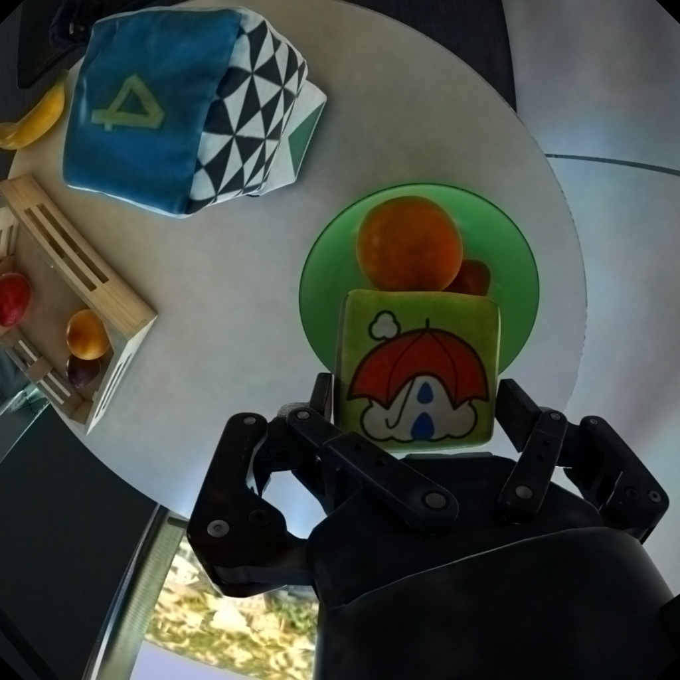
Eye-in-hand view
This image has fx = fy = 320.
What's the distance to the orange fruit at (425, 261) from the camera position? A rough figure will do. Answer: Depth: 17cm.
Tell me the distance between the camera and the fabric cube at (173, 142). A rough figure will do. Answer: Approximately 8cm.
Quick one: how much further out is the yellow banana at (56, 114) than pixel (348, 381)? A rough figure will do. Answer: The yellow banana at (56, 114) is 4cm farther back.
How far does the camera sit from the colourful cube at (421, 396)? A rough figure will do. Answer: The camera is 14cm from the colourful cube at (421, 396).
